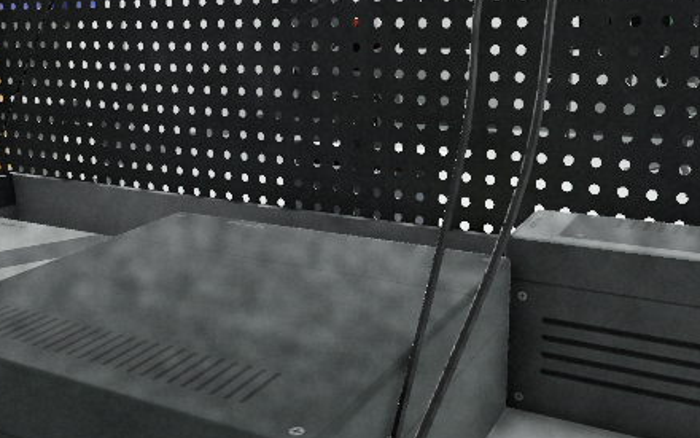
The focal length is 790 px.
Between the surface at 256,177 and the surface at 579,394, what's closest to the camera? the surface at 579,394
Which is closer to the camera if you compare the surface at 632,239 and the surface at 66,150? the surface at 632,239
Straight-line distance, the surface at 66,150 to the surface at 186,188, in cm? 13.7 centimeters
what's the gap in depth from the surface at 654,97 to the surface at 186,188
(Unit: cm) 18.4 centimeters
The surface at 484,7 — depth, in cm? 48.0 centimeters
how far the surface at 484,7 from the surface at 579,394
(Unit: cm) 23.4 centimeters
